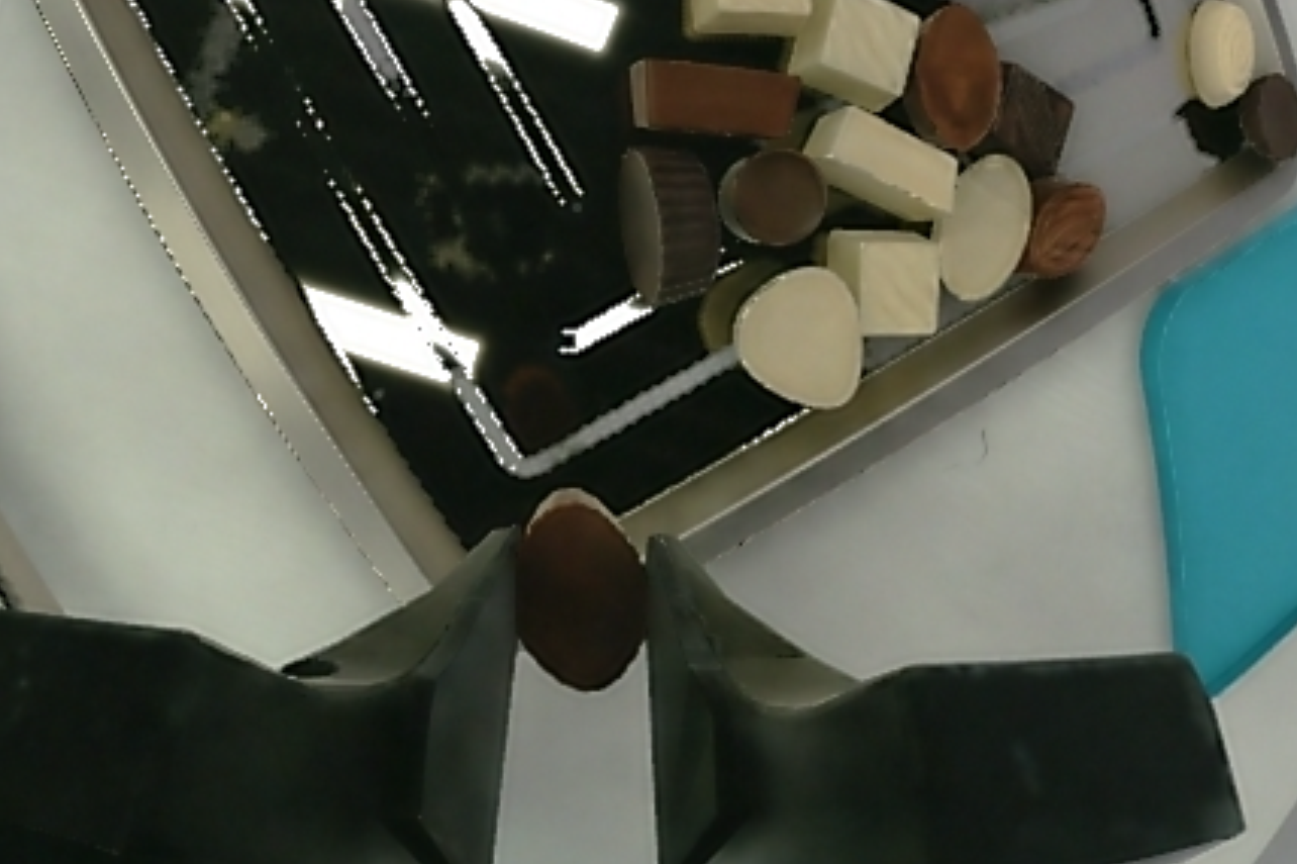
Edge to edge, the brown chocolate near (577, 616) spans 2.4 cm.
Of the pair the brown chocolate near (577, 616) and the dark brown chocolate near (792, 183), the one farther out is the dark brown chocolate.
